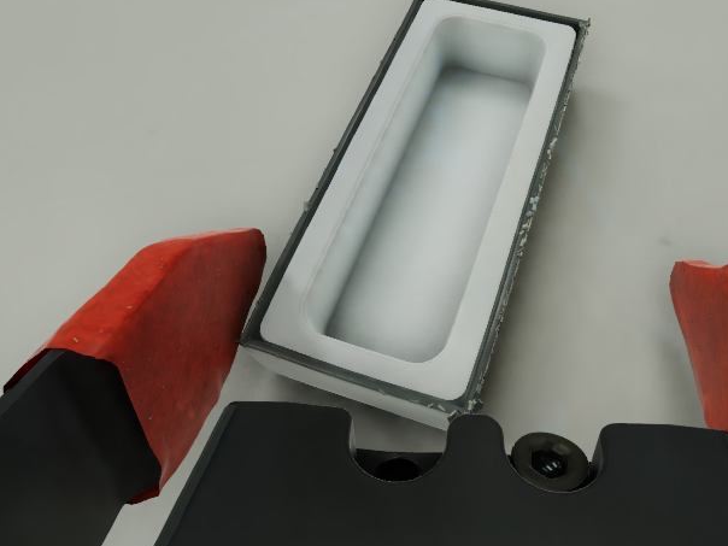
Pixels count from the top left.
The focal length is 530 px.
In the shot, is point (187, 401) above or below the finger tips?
Below
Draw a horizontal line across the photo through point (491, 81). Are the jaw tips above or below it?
Below
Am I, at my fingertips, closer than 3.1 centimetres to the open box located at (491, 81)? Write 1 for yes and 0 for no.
0
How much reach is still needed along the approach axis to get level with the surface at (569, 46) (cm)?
4.6 centimetres
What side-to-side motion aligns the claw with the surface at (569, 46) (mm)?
Right 25 millimetres
